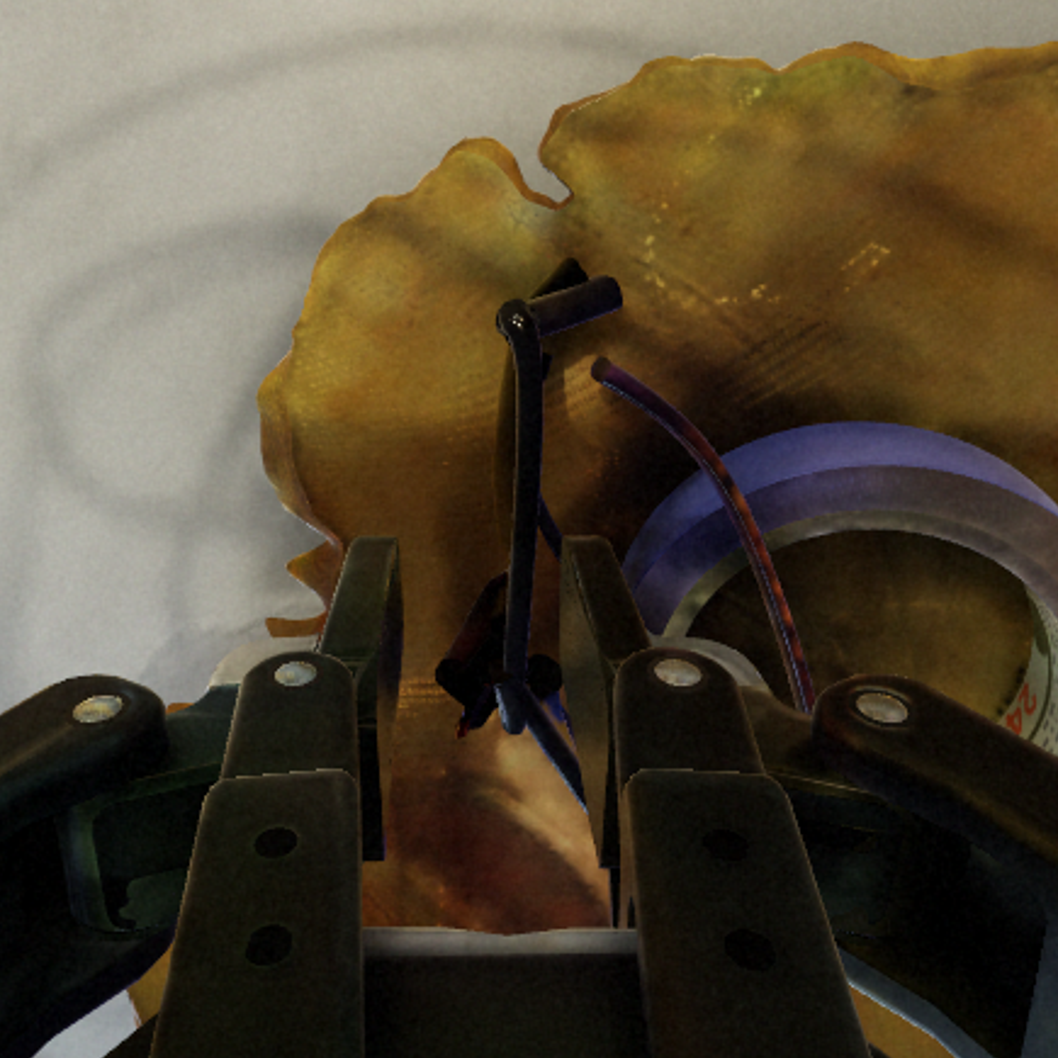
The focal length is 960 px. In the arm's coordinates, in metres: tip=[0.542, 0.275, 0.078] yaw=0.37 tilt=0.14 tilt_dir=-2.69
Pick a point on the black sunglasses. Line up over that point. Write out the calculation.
Black sunglasses: at (485, 684)
Where the gripper would land: (499, 522)
Offset right in the image ≈ 0.001 m
Offset up in the image ≈ -0.021 m
Image right, in the arm's axes = (cos(yaw), sin(yaw)) = (cos(0.37), sin(0.37)) = (0.932, 0.362)
Image up, in the arm's axes = (-sin(yaw), cos(yaw)) = (-0.362, 0.932)
Move = offset right · image right + offset up · image up = 0.001 · (0.932, 0.362) + (-0.021) · (-0.362, 0.932) = (0.009, -0.019) m
Goal = tip + move = (0.542, 0.275) + (0.009, -0.019) = (0.551, 0.256) m
Length of the move = √(0.009² + (-0.019)²) = 0.021 m
Lined up before moving (within 0.02 m)? 0.021 ≥ 0.02, so no
